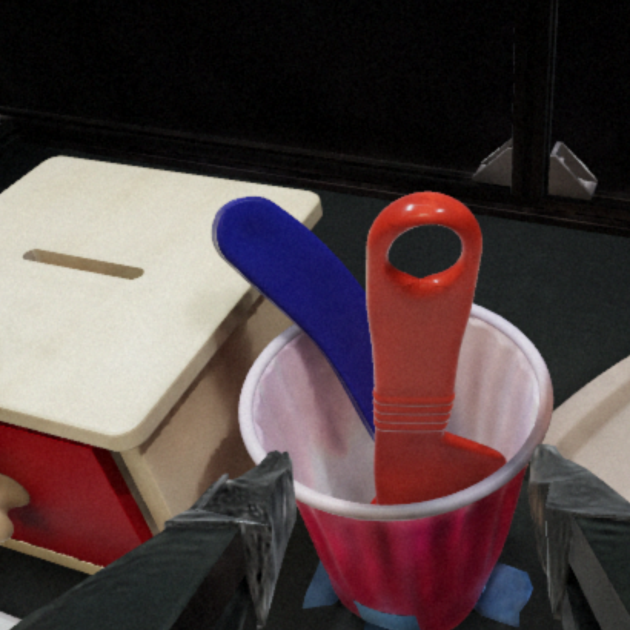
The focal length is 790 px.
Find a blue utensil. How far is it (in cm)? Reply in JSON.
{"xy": [346, 341], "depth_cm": 27.8}
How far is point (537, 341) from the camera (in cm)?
43.1
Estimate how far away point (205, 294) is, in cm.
29.8
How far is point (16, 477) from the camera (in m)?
0.295
